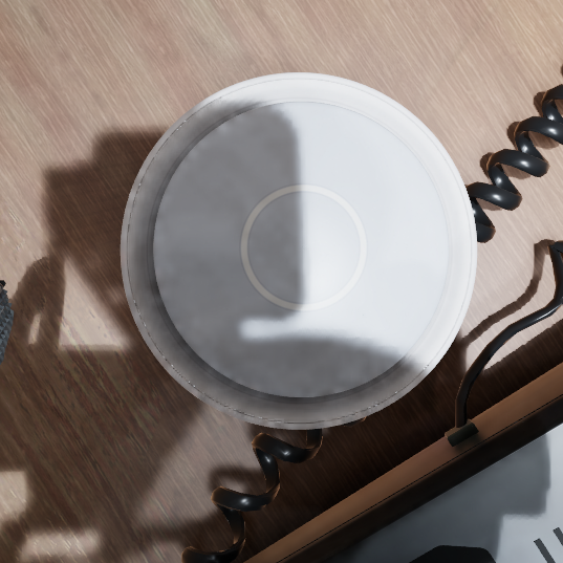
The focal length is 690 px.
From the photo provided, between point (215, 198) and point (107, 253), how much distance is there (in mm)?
70

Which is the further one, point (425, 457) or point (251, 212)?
point (425, 457)

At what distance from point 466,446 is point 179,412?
3.16 inches

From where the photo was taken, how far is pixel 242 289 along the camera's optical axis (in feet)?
0.457

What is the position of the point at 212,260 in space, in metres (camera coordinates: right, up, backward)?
(-0.014, 0.004, -0.140)

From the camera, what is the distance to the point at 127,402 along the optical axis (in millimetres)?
199

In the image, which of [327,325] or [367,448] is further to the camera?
[367,448]

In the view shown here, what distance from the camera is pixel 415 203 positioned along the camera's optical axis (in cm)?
14.4

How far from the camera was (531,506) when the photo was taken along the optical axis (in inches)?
6.33

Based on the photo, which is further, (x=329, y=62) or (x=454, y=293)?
(x=329, y=62)

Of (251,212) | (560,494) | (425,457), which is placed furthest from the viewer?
(425,457)

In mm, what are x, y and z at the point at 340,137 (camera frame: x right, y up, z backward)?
(12, 30, -143)

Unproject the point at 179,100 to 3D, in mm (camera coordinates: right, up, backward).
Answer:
(-30, 53, -201)

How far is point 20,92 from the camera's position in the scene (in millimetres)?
199

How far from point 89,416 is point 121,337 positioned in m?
0.025

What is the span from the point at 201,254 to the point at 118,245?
67mm

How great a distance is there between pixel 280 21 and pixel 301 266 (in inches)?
3.84

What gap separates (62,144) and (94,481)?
0.323 ft

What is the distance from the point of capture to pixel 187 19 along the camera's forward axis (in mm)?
201

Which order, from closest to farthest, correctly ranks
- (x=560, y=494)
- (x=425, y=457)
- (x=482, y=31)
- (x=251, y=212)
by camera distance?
(x=251, y=212), (x=560, y=494), (x=425, y=457), (x=482, y=31)

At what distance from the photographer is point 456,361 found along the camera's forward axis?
204 mm

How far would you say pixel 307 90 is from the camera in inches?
5.86

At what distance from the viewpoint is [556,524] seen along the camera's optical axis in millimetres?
160
